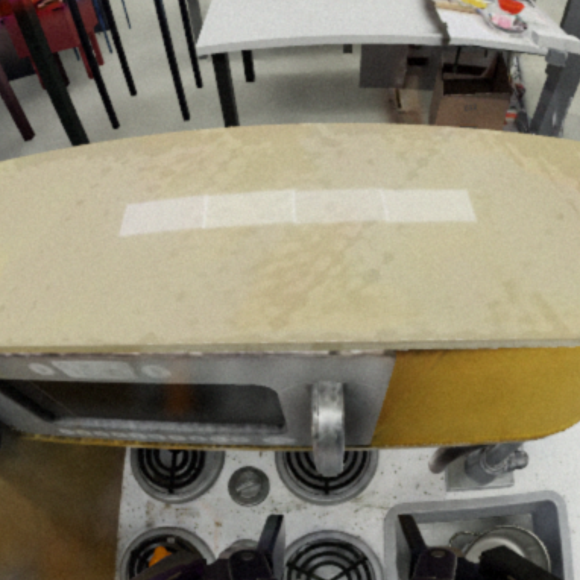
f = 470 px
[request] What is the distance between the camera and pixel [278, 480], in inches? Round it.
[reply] 22 in
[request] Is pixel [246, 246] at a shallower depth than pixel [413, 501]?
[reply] Yes
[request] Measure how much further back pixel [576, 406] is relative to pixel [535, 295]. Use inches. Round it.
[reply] 5 in
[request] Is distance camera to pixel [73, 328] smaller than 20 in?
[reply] Yes
